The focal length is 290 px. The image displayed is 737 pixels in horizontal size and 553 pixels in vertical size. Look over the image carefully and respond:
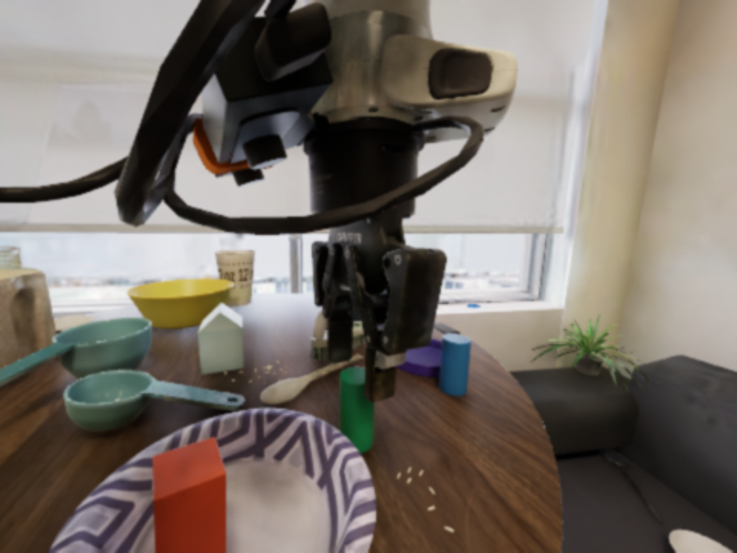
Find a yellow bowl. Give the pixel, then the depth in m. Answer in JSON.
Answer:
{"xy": [172, 306], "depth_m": 0.439}

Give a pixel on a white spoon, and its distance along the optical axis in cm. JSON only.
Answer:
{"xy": [295, 387], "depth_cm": 30.4}

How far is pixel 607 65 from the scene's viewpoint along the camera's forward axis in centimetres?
130.9

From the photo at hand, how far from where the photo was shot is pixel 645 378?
3.877 feet

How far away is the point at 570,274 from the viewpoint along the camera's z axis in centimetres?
145.0

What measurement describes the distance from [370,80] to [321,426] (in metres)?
0.220

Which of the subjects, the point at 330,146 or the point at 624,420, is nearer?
the point at 330,146

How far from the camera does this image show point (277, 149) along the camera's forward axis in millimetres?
135

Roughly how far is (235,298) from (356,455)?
529mm

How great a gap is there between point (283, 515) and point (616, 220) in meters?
1.775

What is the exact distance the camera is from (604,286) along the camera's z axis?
59.50 inches

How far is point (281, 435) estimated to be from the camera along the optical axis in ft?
0.680

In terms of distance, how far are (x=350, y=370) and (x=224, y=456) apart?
4.31 inches

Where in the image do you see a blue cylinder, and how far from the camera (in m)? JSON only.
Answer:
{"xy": [456, 374], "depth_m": 0.317}

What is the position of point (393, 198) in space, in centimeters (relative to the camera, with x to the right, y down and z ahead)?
(0.6, -2.2, 8.5)

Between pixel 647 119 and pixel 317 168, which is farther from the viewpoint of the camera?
pixel 647 119

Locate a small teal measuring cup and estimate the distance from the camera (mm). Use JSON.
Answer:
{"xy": [122, 397], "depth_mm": 259}

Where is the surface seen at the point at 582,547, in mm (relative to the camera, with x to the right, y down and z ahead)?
(576, 756, 879)

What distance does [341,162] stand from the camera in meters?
0.169

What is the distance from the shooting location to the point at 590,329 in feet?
4.718

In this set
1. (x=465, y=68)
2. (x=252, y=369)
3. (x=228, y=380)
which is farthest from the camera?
(x=252, y=369)
